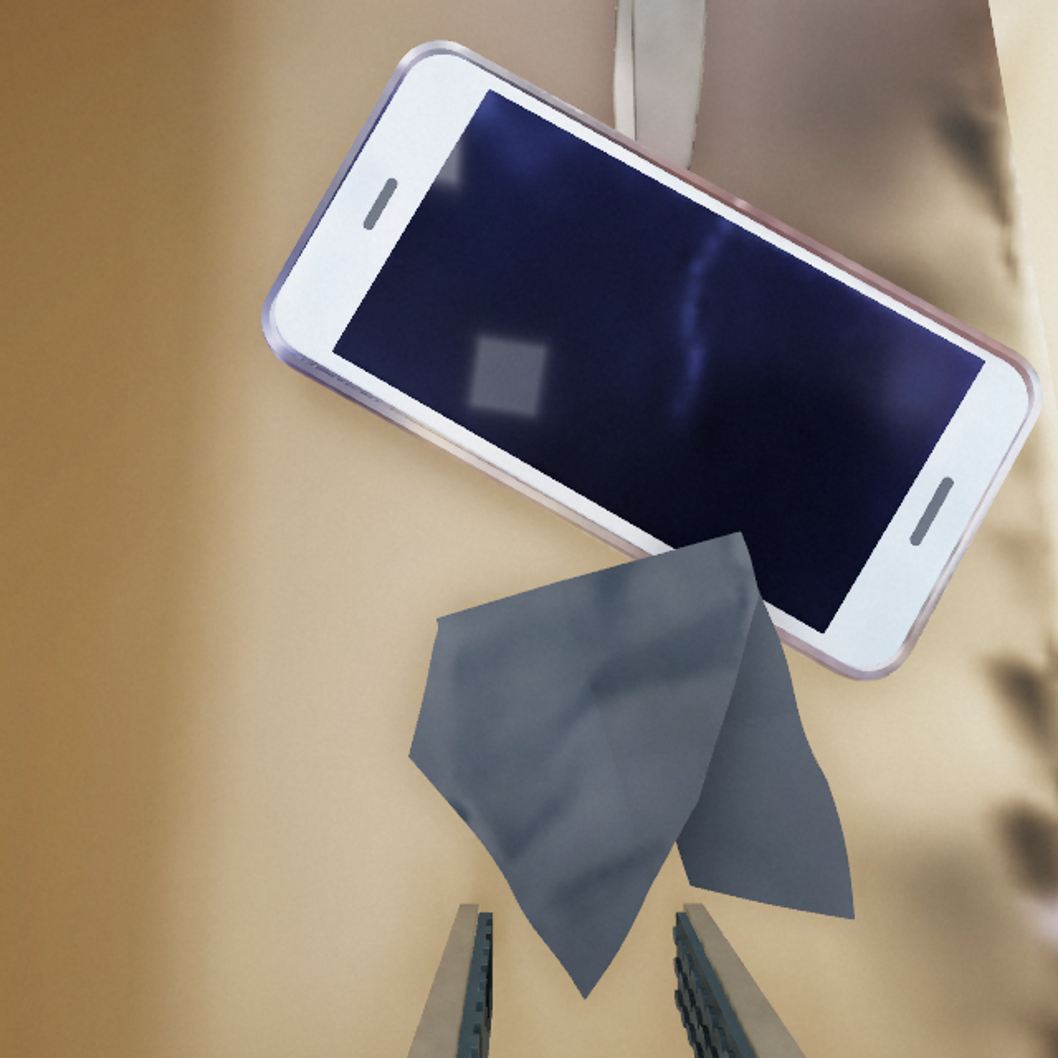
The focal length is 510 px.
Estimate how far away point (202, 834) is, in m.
0.119
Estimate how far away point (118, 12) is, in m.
0.143
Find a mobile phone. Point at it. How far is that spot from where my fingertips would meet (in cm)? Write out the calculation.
Where the fingertips would meet: pixel (582, 958), depth ≈ 10.7 cm
Mobile phone: pixel (673, 400), depth ≈ 11.2 cm
Forward = object depth − fingertip depth = 11.2 − 10.7 = 0.5 cm
Right of the fingertips ≈ 2.1 cm
Down from the fingertips ≈ -11.8 cm
Straight-line distance = √(forward² + right² + down²) = √(0.5² + 2.1² + (-11.8)²) = 12.0 cm
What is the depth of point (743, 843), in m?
0.112
